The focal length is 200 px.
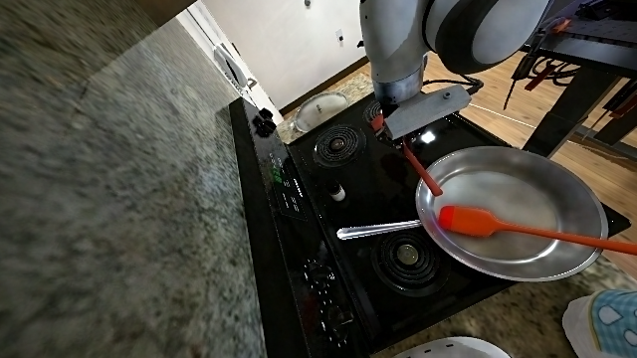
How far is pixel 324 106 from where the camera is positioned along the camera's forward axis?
987mm

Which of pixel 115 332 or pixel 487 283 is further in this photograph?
pixel 487 283

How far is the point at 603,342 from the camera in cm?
30.1

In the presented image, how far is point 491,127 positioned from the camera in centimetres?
151.2

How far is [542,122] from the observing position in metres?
0.683

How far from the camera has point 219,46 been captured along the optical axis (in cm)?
89.9

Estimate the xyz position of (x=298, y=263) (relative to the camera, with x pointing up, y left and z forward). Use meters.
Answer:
(-0.141, 0.034, 0.330)

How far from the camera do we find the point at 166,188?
252mm

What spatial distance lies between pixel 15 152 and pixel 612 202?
6.659 ft

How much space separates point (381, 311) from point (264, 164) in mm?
443

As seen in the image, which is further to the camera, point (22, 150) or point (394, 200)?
point (394, 200)

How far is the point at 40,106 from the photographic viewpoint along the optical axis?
0.573 ft

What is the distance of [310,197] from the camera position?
688 millimetres

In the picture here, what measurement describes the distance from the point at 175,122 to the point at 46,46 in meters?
0.148

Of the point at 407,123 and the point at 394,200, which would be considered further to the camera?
the point at 394,200

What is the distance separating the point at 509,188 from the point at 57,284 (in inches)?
28.56

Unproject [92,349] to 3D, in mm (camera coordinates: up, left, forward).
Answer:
(-112, 148, 129)
